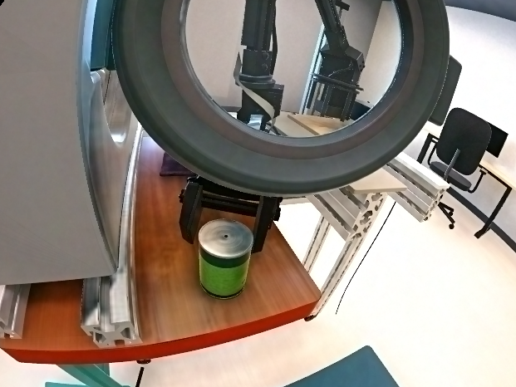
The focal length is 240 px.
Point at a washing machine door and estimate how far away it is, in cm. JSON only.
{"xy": [286, 76], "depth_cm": 13.1}
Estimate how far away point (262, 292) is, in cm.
21.6
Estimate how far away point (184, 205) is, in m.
0.20
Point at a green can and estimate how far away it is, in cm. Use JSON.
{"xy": [235, 242], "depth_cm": 18.1}
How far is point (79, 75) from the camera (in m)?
0.07
